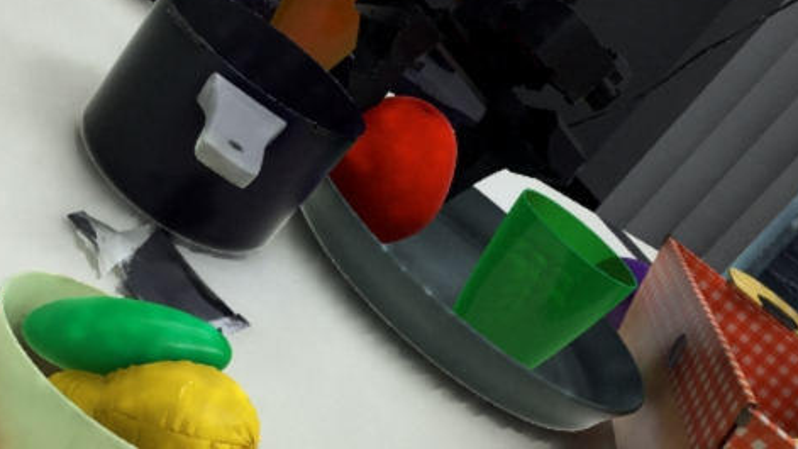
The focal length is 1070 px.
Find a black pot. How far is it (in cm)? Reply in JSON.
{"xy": [244, 136], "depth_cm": 40.2}
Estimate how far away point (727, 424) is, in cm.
48.0
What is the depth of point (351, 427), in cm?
43.7
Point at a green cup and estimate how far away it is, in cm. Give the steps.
Pixel: (534, 273)
Opposite edges: (488, 245), (592, 323)
Size in the image = √((592 - 488)² + (323 - 245)²) = 130 px
Real size ≈ 6.7 cm
Distance from the camera = focal length × real size / size in the image = 1070 × 6.7 / 130 = 55.1 cm
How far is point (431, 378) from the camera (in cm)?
53.0
